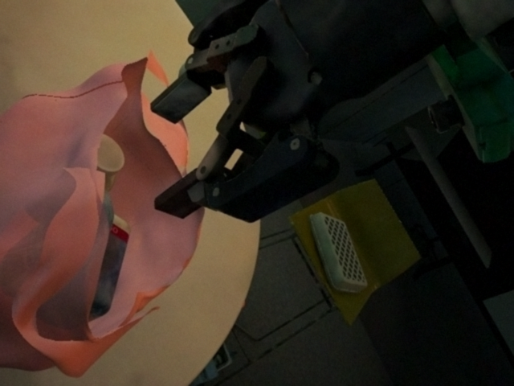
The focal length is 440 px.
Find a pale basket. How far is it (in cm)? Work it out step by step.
Position in the image: (346, 265)
Edges: (322, 213), (352, 293)
Span in the image = √((352 - 322)² + (293 - 213)²) = 85 px
Physical span ≈ 31.2 cm
Distance from the camera = focal length · physical span / span in the image = 440 · 31.2 / 85 = 161.5 cm
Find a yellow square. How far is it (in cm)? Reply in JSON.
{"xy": [377, 219], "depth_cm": 178.9}
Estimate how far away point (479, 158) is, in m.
0.24
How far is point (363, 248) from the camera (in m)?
1.81
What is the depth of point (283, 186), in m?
0.20
